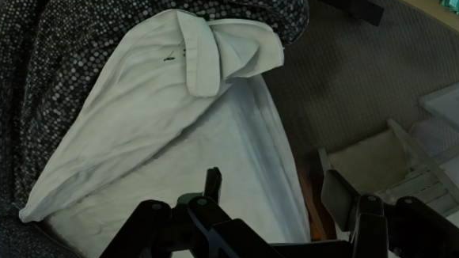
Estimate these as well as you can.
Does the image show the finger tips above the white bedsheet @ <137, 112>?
no
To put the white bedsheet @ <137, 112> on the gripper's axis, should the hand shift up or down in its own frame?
down
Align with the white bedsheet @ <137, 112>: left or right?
left
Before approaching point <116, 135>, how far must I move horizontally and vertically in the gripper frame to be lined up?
left: 8.5 in, down: 2.7 in
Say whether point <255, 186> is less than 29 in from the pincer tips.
yes
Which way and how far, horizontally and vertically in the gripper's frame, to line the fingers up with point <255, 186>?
right: 1.4 in, down: 7.1 in
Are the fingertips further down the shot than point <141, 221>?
no
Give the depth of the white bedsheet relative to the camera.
18.3 in
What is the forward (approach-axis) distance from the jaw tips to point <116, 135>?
12.1 in
